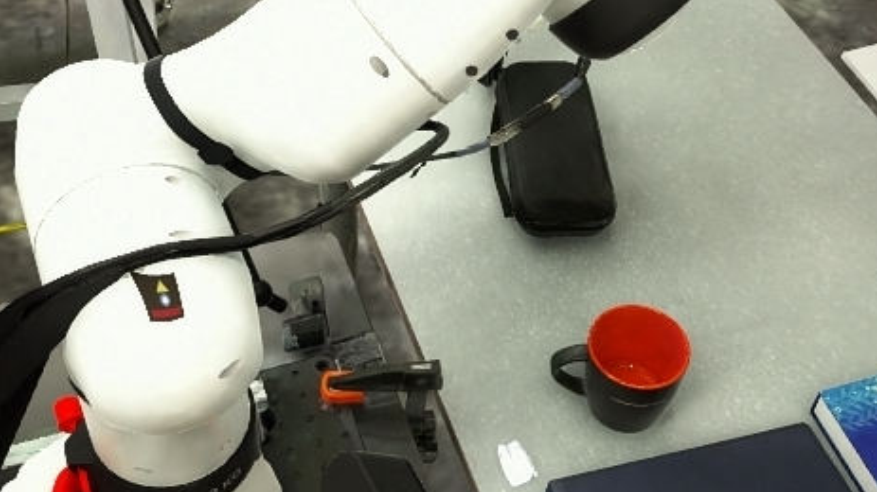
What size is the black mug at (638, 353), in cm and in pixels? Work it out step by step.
Physical size ≈ 11.0 cm
Endpoints: (587, 405), (673, 319)
Size in pixels = sqrt((673 - 587)^2 + (405 - 319)^2) = 122 px
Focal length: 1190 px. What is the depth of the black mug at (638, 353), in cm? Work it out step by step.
Distance from the camera = focal length * physical size / size in pixels = 1190 * 11.0 / 122 = 107.3 cm
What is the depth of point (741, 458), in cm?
103.9
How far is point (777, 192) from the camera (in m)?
1.288
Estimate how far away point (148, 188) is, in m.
0.653
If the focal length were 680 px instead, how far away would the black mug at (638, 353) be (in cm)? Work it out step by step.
Distance from the camera = focal length * physical size / size in pixels = 680 * 11.0 / 122 = 61.3 cm
